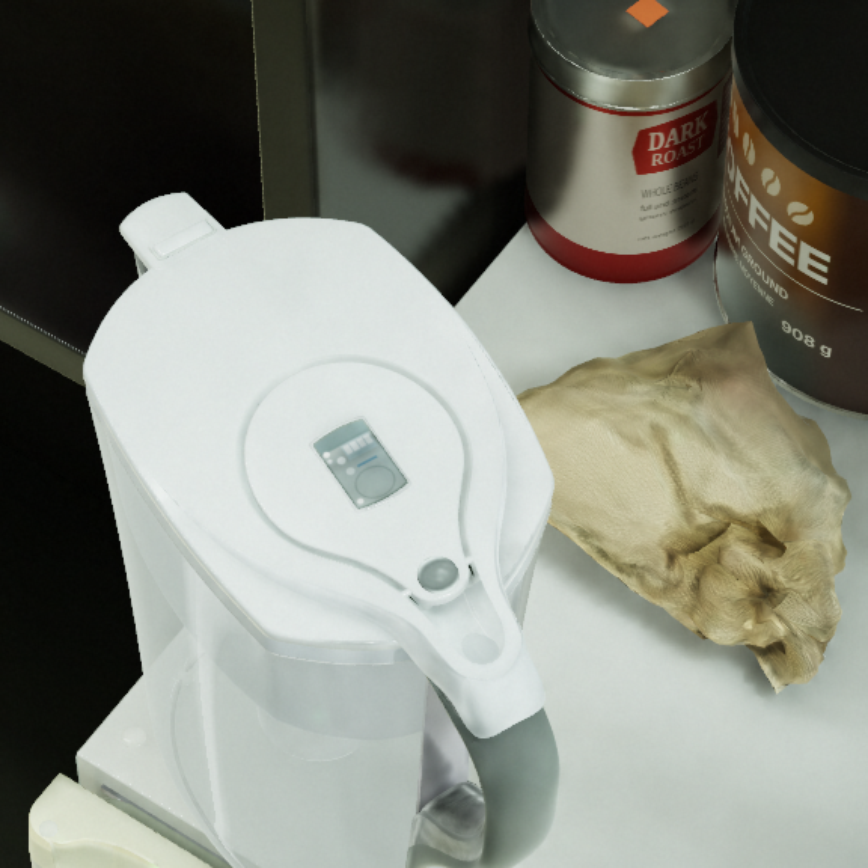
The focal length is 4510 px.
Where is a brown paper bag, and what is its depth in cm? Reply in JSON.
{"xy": [716, 436], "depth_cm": 187.0}
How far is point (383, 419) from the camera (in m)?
1.644
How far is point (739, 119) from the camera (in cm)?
187.9
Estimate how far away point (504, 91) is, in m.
1.969
